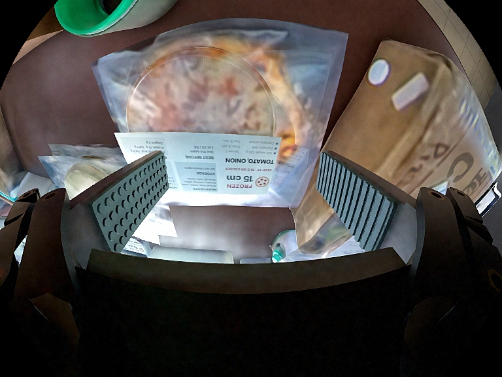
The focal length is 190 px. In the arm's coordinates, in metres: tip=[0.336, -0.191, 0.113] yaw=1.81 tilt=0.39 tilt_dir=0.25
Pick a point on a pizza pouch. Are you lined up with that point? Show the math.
Pizza pouch: pixel (221, 91)
Going straight down, the gripper lands at: (242, 129)
Gap right in the picture ≈ -0.015 m
Gap up in the picture ≈ 0.031 m
Picture right, in the arm's axes = (cos(yaw), sin(yaw)) = (cos(1.81), sin(1.81)) = (-0.237, 0.972)
Picture up, in the arm's axes = (-sin(yaw), cos(yaw)) = (-0.972, -0.237)
Move = gap right * picture right + gap up * picture up = -0.015 * (-0.237, 0.972) + 0.031 * (-0.972, -0.237) = (-0.027, -0.022) m
New position = tip + move = (0.336, -0.191) + (-0.027, -0.022) = (0.309, -0.213) m
Distance to move = sqrt((-0.027)^2 + (-0.022)^2) = 0.035 m
Lined up (within 0.02 m)? 0.035 >= 0.02, so no
